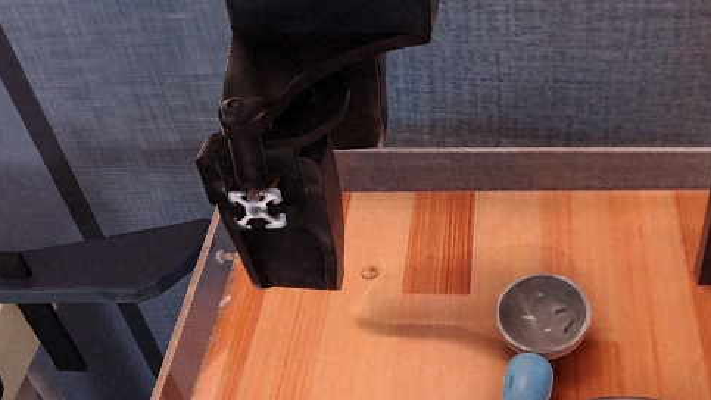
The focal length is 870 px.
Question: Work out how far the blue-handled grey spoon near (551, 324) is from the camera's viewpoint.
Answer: about 34.9 cm

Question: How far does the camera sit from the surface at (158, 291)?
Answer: about 40.3 cm

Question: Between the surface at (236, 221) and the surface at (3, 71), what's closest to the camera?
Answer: the surface at (236, 221)

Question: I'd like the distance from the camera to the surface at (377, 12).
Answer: about 19.2 cm

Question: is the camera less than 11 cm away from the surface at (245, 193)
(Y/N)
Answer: N

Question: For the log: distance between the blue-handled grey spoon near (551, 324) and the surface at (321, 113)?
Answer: about 19.4 cm

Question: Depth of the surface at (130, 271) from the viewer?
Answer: about 40.4 cm

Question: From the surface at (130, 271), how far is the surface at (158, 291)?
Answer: about 1.6 cm

